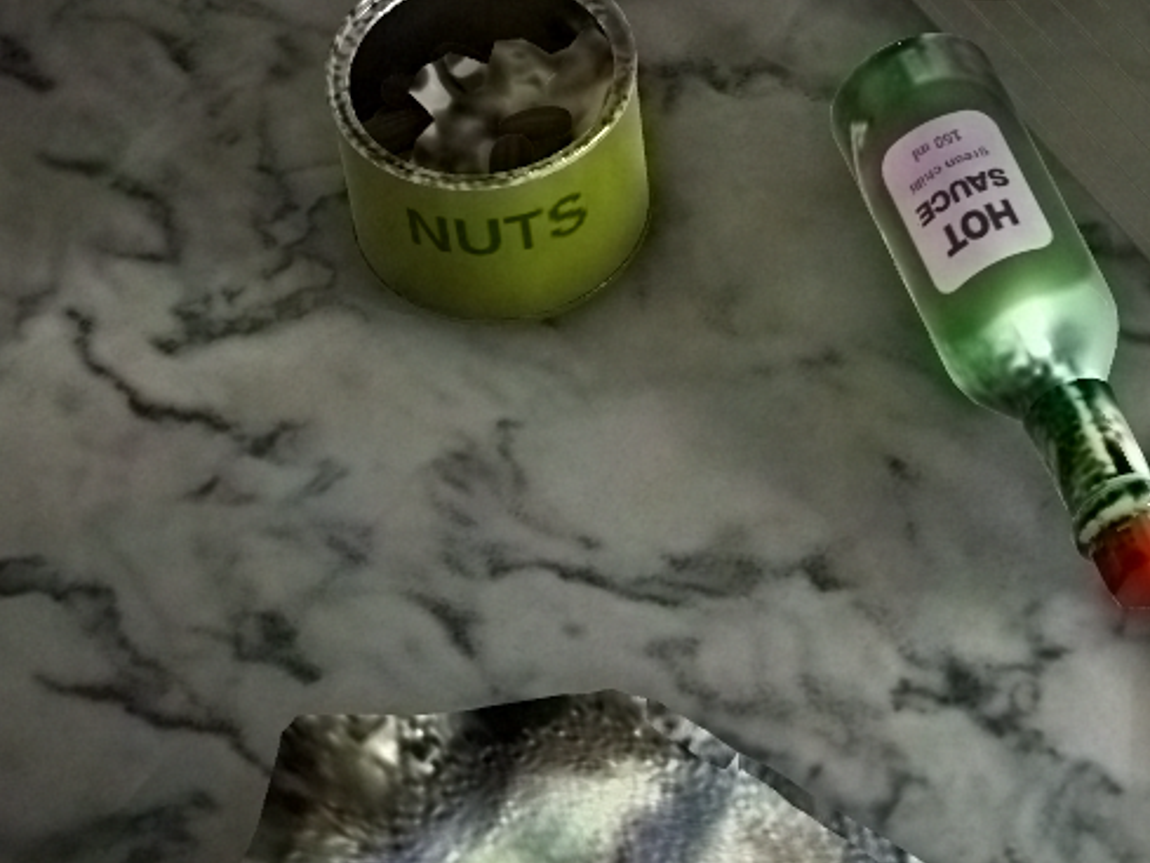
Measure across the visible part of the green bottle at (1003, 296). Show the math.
True size ≈ 4.8 cm
Edge pixels: (929, 334), (1090, 254)
Apparent size = sqrt((1090 - 929)^2 + (334 - 254)^2) = 180 px
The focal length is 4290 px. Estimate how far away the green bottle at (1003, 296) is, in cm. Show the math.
Distance from the camera = focal length * true size / apparent size = 4290 * 4.8 / 180 = 114.4 cm
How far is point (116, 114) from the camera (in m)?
1.226
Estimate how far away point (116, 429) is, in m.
1.158
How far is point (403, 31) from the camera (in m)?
1.193
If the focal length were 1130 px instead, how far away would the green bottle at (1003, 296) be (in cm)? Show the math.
Distance from the camera = focal length * true size / apparent size = 1130 * 4.8 / 180 = 30.1 cm
